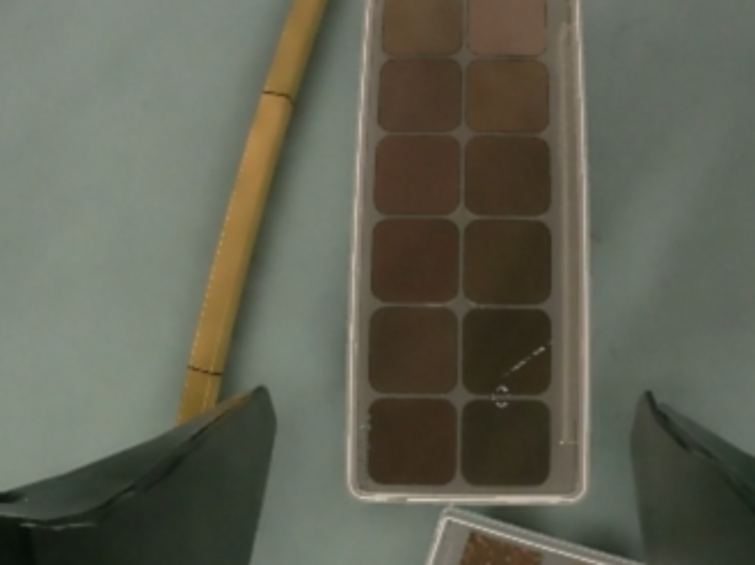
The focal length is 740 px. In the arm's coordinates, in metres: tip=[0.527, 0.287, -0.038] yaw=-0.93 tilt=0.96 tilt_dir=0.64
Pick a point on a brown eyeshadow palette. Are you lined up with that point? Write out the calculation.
Brown eyeshadow palette: at (449, 305)
Going straight down, the gripper lands at: (454, 393)
Gap right in the picture ≈ -0.001 m
Gap up in the picture ≈ 0.018 m
Picture right, in the arm's axes = (cos(yaw), sin(yaw)) = (cos(-0.93), sin(-0.93)) = (0.598, -0.802)
Picture up, in the arm's axes = (-sin(yaw), cos(yaw)) = (0.802, 0.598)
Move = gap right × picture right + gap up × picture up = -0.001 × (0.598, -0.802) + 0.018 × (0.802, 0.598) = (0.014, 0.012) m
Goal = tip + move = (0.527, 0.287) + (0.014, 0.012) = (0.541, 0.299) m
Length of the move = √(0.014² + 0.012²) = 0.018 m
Lined up (within 0.02 m)? 0.018 < 0.02, so yes
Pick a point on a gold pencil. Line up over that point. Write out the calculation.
Gold pencil: at (261, 140)
Going straight down, the gripper lands at: (454, 393)
Gap right in the picture ≈ -0.046 m
Gap up in the picture ≈ 0.058 m
Picture right, in the arm's axes = (cos(yaw), sin(yaw)) = (cos(-0.93), sin(-0.93)) = (0.598, -0.802)
Picture up, in the arm's axes = (-sin(yaw), cos(yaw)) = (0.802, 0.598)
Move = gap right × picture right + gap up × picture up = -0.046 × (0.598, -0.802) + 0.058 × (0.802, 0.598) = (0.019, 0.072) m
Goal = tip + move = (0.527, 0.287) + (0.019, 0.072) = (0.546, 0.359) m
Length of the move = √(0.019² + 0.072²) = 0.074 m
Lined up before the move (within 0.02 m)? 0.074 ≥ 0.02, so no
